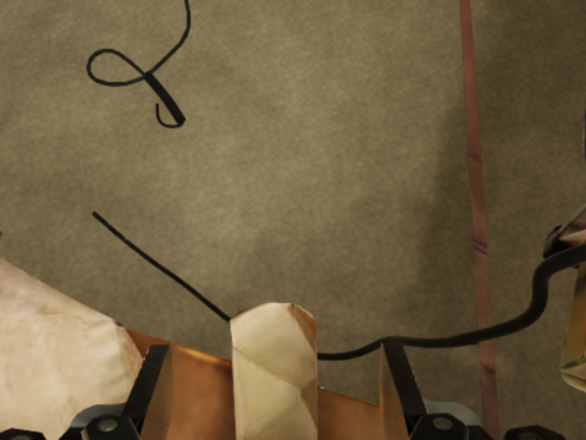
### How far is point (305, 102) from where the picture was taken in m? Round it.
Approx. 1.3 meters.

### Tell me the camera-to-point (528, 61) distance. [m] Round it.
Approx. 1.3 meters.

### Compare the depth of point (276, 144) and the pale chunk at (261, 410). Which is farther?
Point (276, 144).

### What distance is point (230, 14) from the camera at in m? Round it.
Approx. 1.3 meters.

